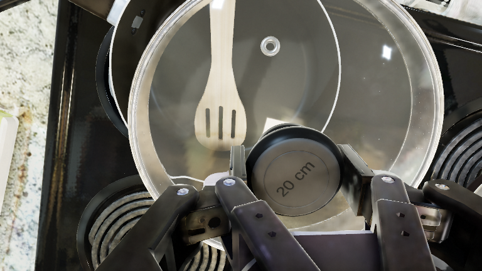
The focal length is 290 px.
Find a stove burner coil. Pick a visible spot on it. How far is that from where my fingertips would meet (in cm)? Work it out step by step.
Where the fingertips would meet: at (288, 158), depth ≈ 16.8 cm
Stove burner coil: at (113, 228), depth ≈ 39.7 cm
Ahead = object depth − fingertip depth = 39.7 − 16.8 = 22.9 cm
Right of the fingertips ≈ -20.0 cm
Down from the fingertips ≈ 11.3 cm
Straight-line distance = √(ahead² + right² + down²) = √(22.9² + (-20.0)² + 11.3²) = 32.4 cm
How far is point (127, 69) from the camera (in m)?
0.295
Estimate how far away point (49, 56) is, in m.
0.412
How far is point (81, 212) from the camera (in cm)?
40.9
